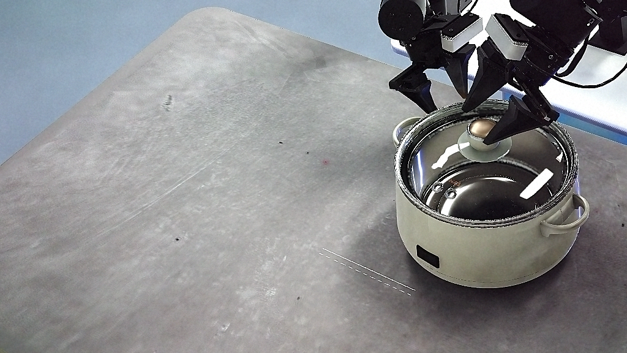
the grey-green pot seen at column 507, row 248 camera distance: 5 feet
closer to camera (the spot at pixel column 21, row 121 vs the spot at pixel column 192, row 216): The spot at pixel column 192, row 216
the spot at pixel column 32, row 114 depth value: 10 feet
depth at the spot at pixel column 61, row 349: 5 feet
